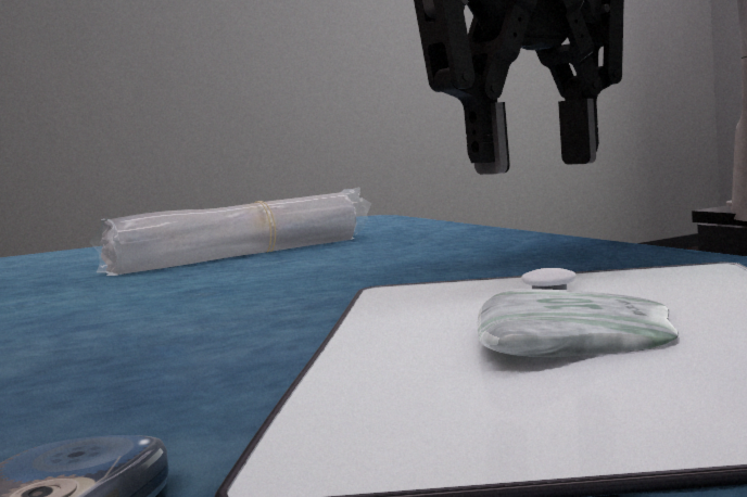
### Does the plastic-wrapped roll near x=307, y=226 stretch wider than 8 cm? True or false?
False

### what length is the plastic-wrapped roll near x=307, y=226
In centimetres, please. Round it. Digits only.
23

